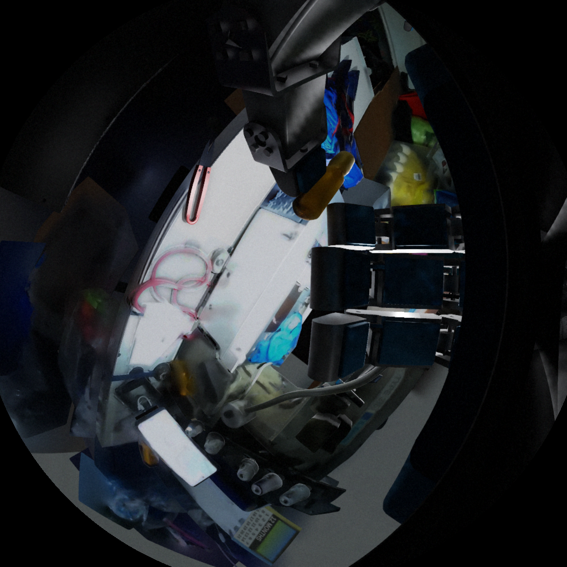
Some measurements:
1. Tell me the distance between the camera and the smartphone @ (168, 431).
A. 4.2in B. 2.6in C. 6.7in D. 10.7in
D.
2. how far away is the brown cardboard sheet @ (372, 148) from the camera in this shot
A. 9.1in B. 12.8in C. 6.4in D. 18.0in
D.
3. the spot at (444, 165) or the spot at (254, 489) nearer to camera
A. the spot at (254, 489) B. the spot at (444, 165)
A.
